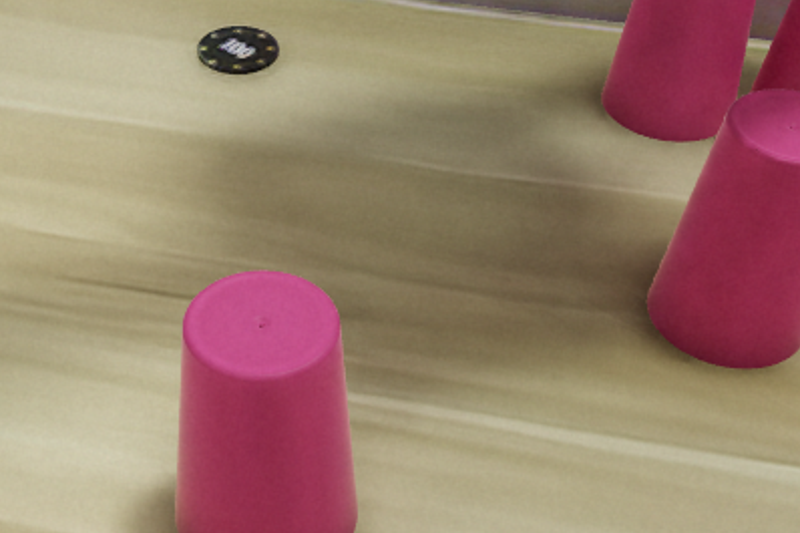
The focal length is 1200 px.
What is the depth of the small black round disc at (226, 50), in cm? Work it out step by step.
Actual size ≈ 3.9 cm
Edges: (196, 50), (279, 50)
Size in the image = 279 − 196 = 83 px
Depth = focal length × actual size ÷ size in the image = 1200 × 3.9 ÷ 83 = 56.4 cm
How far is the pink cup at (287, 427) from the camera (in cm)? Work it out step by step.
Actual size ≈ 4.9 cm
Edges: (179, 427), (349, 427)
Size in the image = 349 − 179 = 170 px
Depth = focal length × actual size ÷ size in the image = 1200 × 4.9 ÷ 170 = 34.6 cm
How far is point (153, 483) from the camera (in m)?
0.40
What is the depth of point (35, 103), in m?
0.55
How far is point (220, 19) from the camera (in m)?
0.60
